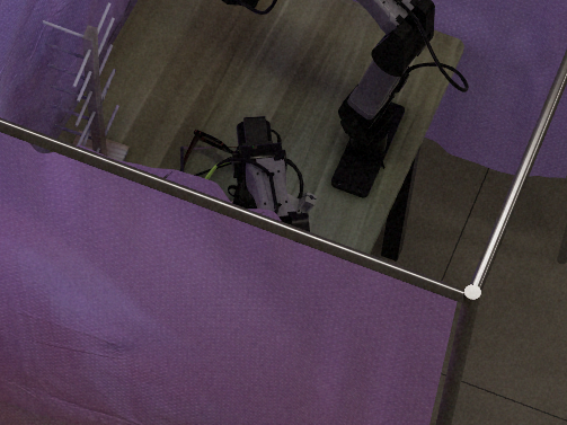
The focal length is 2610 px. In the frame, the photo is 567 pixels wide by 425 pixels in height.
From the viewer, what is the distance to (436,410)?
17.047 feet

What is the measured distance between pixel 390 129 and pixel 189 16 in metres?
0.43

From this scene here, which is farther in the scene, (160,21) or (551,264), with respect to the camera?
(551,264)

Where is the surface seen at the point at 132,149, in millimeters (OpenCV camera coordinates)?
(-265, -111, 4602)

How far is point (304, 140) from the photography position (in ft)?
15.18

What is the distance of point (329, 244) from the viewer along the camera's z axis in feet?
11.09

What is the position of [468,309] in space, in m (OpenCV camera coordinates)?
(0.238, 0.125, 3.362)

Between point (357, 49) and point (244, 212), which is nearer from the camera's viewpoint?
point (244, 212)

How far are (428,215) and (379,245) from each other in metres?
0.13

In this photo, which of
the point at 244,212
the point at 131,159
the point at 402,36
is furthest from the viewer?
the point at 131,159

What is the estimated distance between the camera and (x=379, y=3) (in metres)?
4.20

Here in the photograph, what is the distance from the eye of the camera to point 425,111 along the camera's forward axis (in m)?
4.67

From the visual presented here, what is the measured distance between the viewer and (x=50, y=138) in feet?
11.29

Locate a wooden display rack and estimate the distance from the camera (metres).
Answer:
(94, 109), 4.408 metres

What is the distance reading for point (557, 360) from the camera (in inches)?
207.21

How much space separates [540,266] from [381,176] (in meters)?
0.87

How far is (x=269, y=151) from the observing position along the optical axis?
421.7 centimetres

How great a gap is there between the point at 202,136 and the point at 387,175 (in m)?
0.33
